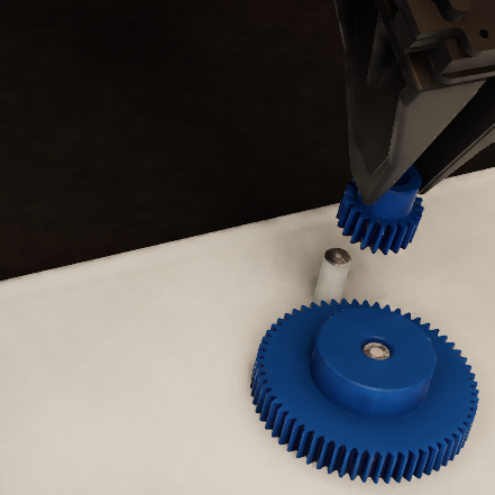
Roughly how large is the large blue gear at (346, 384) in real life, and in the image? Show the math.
Physical span ≈ 6.1 cm
Edges: (257, 355), (471, 426)
Span in the image = √((471 - 257)² + (426 - 355)²) = 225 px
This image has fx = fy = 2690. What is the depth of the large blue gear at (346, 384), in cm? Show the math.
Depth = focal length · physical span / span in the image = 2690 · 6.1 / 225 = 72.9 cm
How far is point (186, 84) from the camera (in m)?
0.841
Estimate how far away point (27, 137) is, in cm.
80.4
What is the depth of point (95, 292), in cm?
75.1
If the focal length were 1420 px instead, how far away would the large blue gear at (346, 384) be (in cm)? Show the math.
Depth = focal length · physical span / span in the image = 1420 · 6.1 / 225 = 38.5 cm
